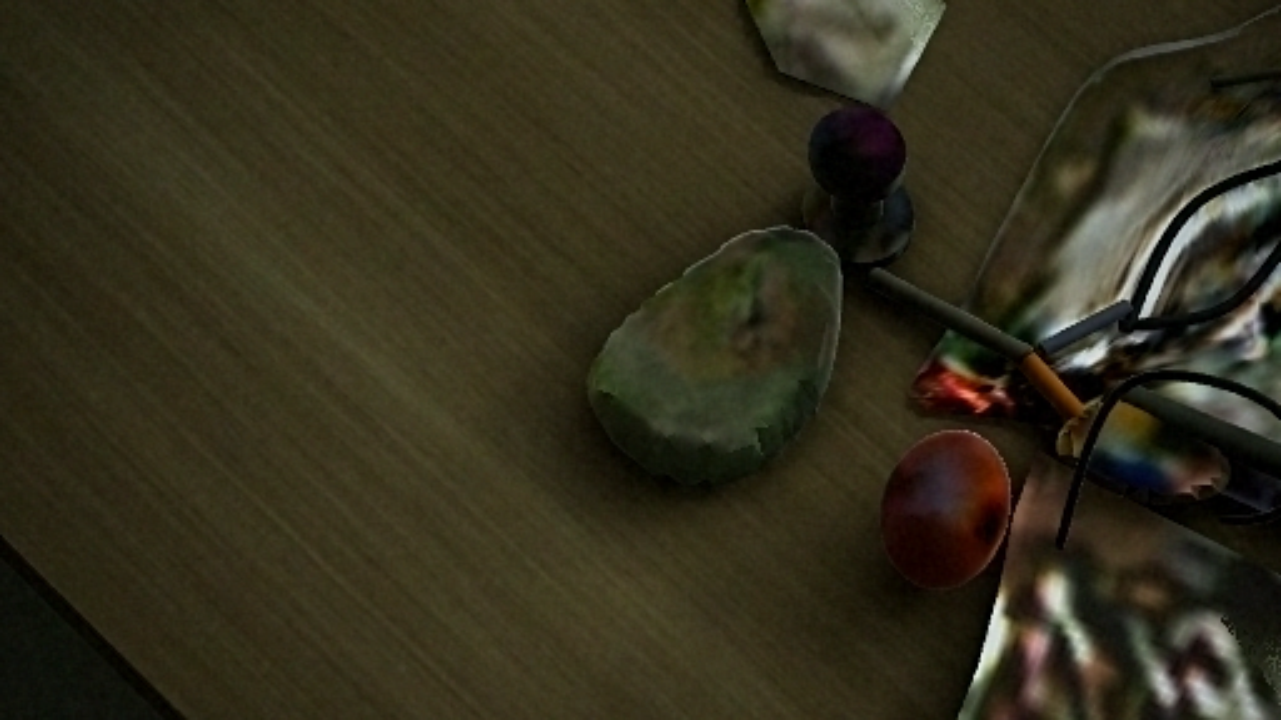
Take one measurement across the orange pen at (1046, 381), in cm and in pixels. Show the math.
Physical size ≈ 3.1 cm
Edges: (1026, 359), (1078, 417)
Size in the image = √((1078 - 1026)² + (417 - 359)²) = 78 px
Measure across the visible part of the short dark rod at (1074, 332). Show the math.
Physical size ≈ 4.0 cm
Edges: (1040, 349), (1130, 305)
Size in the image = √((1130 - 1040)² + (349 - 305)²) = 100 px
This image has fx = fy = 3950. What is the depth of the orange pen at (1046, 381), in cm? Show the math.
Depth = focal length × physical size / size in the image = 3950 × 3.1 / 78 = 157.0 cm
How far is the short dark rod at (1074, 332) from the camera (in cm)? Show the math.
Depth = focal length × physical size / size in the image = 3950 × 4.0 / 100 = 158.0 cm
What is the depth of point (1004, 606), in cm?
148.3
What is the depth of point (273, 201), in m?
1.587
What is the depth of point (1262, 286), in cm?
154.5
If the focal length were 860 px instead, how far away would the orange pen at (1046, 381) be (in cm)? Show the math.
Depth = focal length × physical size / size in the image = 860 × 3.1 / 78 = 34.2 cm
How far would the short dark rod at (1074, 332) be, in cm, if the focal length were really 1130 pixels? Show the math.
Depth = focal length × physical size / size in the image = 1130 × 4.0 / 100 = 45.2 cm
